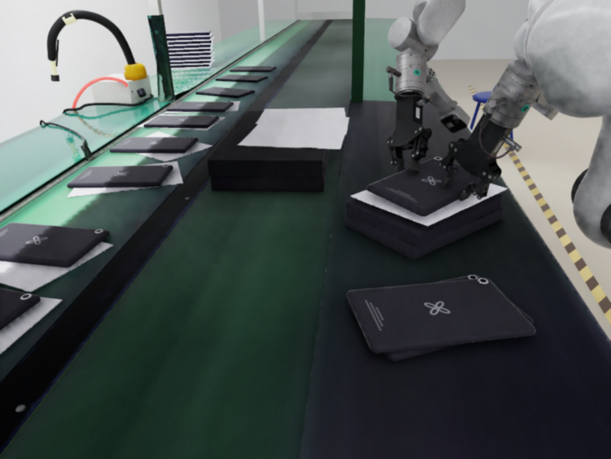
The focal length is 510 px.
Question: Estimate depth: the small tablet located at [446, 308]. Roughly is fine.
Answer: 64 cm, roughly.

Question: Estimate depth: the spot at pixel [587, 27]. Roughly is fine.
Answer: 32 cm, roughly.

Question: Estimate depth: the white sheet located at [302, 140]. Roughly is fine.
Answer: 115 cm, roughly.

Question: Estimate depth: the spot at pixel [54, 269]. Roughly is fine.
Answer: 80 cm, roughly.

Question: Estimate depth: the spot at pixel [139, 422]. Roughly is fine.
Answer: 52 cm, roughly.

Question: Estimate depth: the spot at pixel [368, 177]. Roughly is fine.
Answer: 111 cm, roughly.

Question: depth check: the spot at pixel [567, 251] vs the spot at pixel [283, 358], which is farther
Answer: Farther: the spot at pixel [567, 251]

